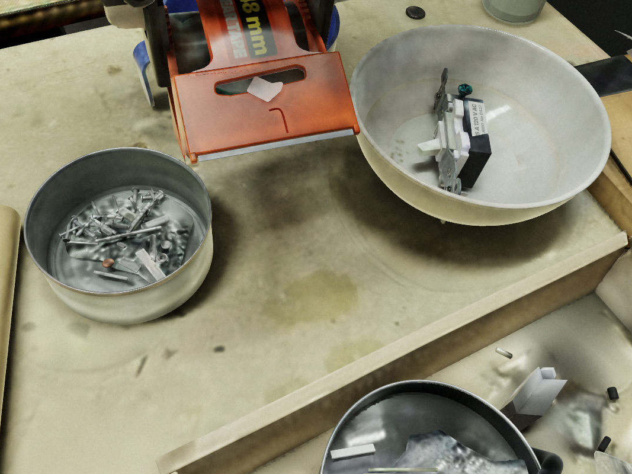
### The orange-red package at 272,50 vs the wall switch at 464,123: is the first one farther from the camera?
nope

### How far back from the lens is the blue bowl at 141,54? I need it in cm. Roughly is fine. Don't use digits.
thirty-two centimetres

### Camera distance of pixel 49,50? I need it in cm. Roughly is fine. Don't use digits.
thirty-seven centimetres

### how far away is the orange-red package at 272,50 from the wall switch at 464,123
I need it in cm. Roughly is fine. Don't use digits.
seventeen centimetres

### distance camera pixel 313,217
I need it in cm. Roughly is fine. Don't use digits.
thirty-two centimetres

